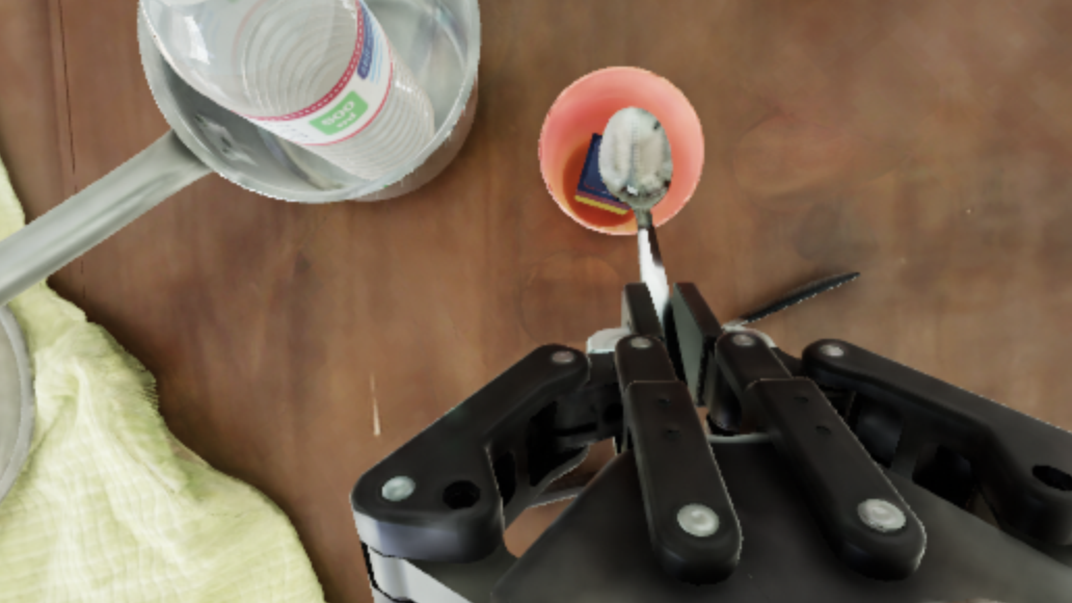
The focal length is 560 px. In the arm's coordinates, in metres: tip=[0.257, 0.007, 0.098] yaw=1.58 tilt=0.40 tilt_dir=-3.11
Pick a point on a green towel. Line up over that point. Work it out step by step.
Green towel: pixel (148, 560)
Where the gripper would land: (606, 296)
Gap right in the picture ≈ -0.266 m
Gap up in the picture ≈ -0.145 m
Picture right, in the arm's axes = (cos(yaw), sin(yaw)) = (cos(1.58), sin(1.58)) = (-0.009, 1.000)
Picture up, in the arm's axes = (-sin(yaw), cos(yaw)) = (-1.000, -0.009)
Move = gap right * picture right + gap up * picture up = -0.266 * (-0.009, 1.000) + (-0.145) * (-1.000, -0.009) = (0.147, -0.265) m
Goal = tip + move = (0.257, 0.007) + (0.147, -0.265) = (0.404, -0.258) m
Length of the move = sqrt(0.147^2 + (-0.265)^2) = 0.303 m
Already lined up (within 0.02 m)? 0.303 >= 0.02, so no
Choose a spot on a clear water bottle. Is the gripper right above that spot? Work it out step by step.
Clear water bottle: pixel (320, 53)
Where the gripper would land: (606, 296)
Gap right in the picture ≈ -0.105 m
Gap up in the picture ≈ 0.084 m
Picture right, in the arm's axes = (cos(yaw), sin(yaw)) = (cos(1.58), sin(1.58)) = (-0.009, 1.000)
Picture up, in the arm's axes = (-sin(yaw), cos(yaw)) = (-1.000, -0.009)
Move = gap right * picture right + gap up * picture up = -0.105 * (-0.009, 1.000) + 0.084 * (-1.000, -0.009) = (-0.083, -0.106) m
Goal = tip + move = (0.257, 0.007) + (-0.083, -0.106) = (0.174, -0.099) m
Length of the move = sqrt((-0.083)^2 + (-0.106)^2) = 0.135 m
Lined up (within 0.02 m)? 0.135 >= 0.02, so no
